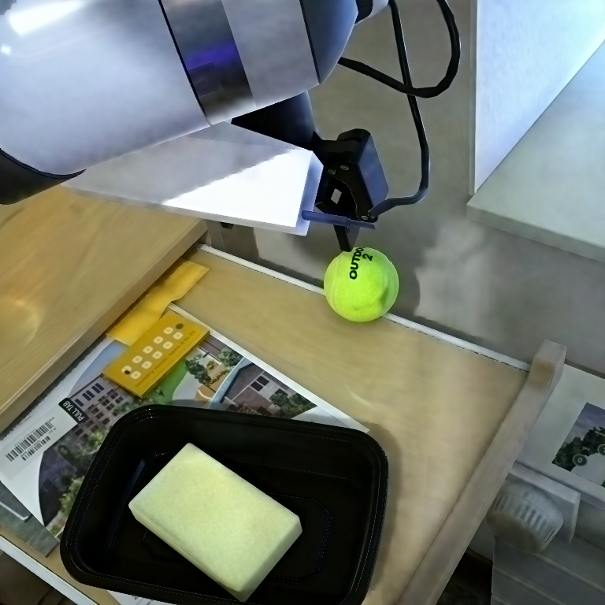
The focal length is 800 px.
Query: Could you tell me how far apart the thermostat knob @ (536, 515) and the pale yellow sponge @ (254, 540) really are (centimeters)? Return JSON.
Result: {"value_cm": 26.5}
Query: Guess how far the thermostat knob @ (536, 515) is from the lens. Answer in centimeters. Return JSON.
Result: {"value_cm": 68.8}
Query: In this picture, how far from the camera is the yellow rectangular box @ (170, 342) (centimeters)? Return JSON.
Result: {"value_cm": 73.1}
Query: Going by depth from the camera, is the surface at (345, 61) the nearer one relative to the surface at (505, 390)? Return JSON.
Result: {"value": true}
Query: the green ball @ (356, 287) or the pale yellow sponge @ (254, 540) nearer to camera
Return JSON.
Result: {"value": "pale yellow sponge"}
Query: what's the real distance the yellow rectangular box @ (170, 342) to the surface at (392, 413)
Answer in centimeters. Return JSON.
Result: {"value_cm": 21.5}
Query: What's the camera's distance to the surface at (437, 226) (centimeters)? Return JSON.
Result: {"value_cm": 76.9}
